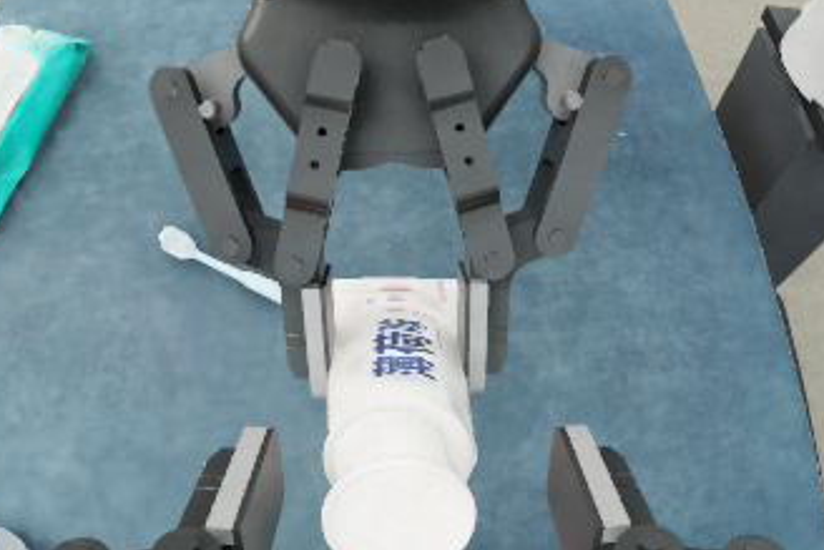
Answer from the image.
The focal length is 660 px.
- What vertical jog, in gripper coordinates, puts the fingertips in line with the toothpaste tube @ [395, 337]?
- up 1.2 cm
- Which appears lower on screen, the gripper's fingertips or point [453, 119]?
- the gripper's fingertips
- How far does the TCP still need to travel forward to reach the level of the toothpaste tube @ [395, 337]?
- approx. 4.4 cm
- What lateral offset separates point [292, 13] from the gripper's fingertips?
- left 3.2 cm
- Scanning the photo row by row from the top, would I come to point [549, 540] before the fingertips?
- no
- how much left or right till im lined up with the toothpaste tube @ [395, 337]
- left 0.5 cm
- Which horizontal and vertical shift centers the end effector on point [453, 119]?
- right 1.0 cm / up 7.2 cm
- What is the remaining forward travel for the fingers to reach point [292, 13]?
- approx. 5.3 cm
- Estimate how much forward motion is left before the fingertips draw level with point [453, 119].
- approx. 4.7 cm
